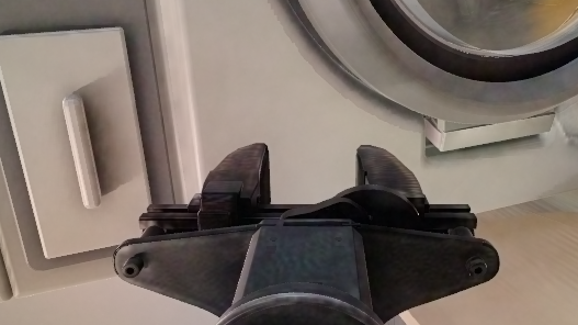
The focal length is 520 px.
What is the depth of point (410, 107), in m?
0.252
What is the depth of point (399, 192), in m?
0.149
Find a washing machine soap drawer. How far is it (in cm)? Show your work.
Position in the image: (110, 191)
Edge pixels: (56, 31), (99, 248)
Apparent size = √((99 - 56)² + (248 - 31)²) = 221 px
Real size ≈ 9.9 cm
Depth = focal length × real size / apparent size = 520 × 9.9 / 221 = 23.3 cm
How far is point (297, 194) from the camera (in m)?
0.259
